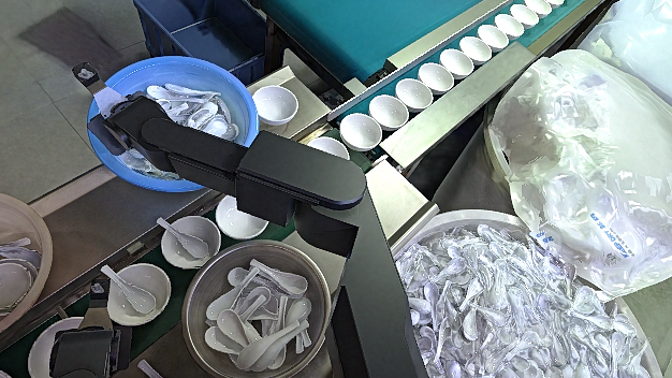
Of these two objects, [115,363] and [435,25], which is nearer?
[115,363]

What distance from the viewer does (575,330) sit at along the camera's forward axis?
1.030 m

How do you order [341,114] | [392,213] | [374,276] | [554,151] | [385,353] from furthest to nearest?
1. [554,151]
2. [341,114]
3. [392,213]
4. [374,276]
5. [385,353]

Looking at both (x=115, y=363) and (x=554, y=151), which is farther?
(x=554, y=151)

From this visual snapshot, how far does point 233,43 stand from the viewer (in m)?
2.009

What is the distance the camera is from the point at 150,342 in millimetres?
737

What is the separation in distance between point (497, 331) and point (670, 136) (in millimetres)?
1025

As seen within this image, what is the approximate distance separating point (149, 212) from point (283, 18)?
0.833 metres

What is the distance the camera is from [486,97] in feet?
3.936

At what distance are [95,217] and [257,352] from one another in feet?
1.465

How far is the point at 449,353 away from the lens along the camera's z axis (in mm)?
1000

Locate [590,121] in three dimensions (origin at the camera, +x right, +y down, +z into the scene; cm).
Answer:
(87.6, -23.1, 130.8)

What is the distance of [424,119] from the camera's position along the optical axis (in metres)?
1.099

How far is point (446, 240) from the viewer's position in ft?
3.685

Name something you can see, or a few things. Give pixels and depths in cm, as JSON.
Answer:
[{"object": "white spoon", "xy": [259, 345], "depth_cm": 66.1}, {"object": "white sack", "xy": [563, 137], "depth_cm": 123.8}, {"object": "white bowl", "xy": [201, 223], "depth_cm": 83.6}]

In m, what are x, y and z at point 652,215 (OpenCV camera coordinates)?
(0.960, 0.080, 1.155)

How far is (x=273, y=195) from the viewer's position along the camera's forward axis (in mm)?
498

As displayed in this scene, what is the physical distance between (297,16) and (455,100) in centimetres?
60.0
